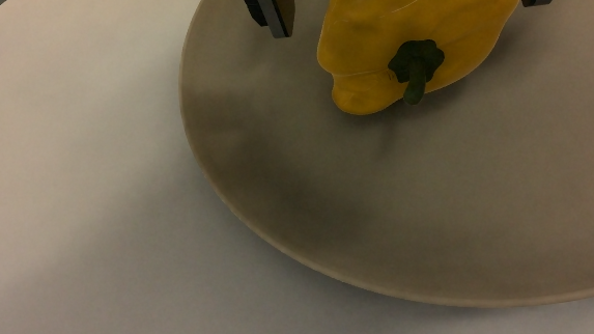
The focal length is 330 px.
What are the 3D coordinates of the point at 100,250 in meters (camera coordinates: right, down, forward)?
(-0.095, 0.040, 0.161)

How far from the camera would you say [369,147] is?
13.9 cm

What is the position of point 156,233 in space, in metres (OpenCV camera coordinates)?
(-0.066, 0.031, 0.156)

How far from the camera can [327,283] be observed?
0.128 metres

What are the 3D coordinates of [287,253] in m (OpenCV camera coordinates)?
(-0.003, 0.028, 0.107)

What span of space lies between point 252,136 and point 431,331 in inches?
4.18

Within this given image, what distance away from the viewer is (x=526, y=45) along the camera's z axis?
0.139 m

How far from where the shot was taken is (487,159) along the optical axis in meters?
0.125

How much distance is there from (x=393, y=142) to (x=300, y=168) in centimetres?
4.1

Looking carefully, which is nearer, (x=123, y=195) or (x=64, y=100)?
(x=123, y=195)

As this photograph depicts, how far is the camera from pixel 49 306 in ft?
0.512

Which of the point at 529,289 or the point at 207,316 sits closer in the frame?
the point at 529,289

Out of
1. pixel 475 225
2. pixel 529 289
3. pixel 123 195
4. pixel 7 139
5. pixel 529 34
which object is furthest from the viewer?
pixel 7 139

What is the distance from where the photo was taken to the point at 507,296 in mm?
88

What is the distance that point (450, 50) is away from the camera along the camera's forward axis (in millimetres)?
112

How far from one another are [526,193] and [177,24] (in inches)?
8.40

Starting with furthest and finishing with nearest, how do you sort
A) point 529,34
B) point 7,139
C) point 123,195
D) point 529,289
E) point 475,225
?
point 7,139 > point 123,195 > point 529,34 > point 475,225 > point 529,289

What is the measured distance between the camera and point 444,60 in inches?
4.51

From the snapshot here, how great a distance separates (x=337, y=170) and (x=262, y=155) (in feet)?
0.115

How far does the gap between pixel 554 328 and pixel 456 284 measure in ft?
0.124

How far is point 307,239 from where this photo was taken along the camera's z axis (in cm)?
11.9
